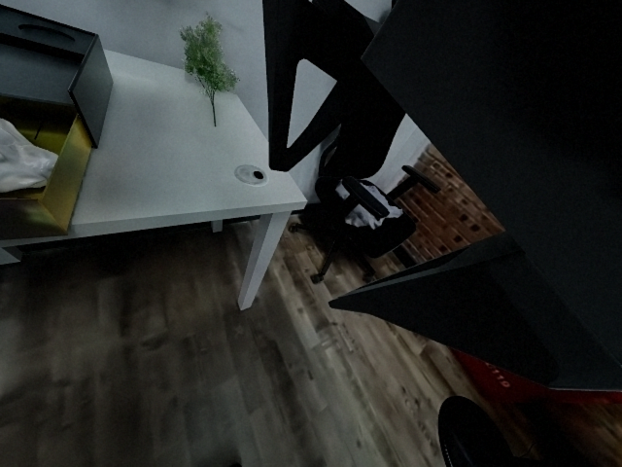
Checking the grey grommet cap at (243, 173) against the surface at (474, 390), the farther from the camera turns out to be the surface at (474, 390).
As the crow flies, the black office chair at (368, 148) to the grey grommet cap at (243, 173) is 89 centimetres.
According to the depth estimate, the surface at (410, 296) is 5 centimetres from the camera.
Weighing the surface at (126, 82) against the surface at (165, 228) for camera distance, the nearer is the surface at (126, 82).
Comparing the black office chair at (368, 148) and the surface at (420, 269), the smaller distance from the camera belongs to the surface at (420, 269).
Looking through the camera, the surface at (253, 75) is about 69 centimetres away.
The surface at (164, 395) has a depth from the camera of 67 centimetres.
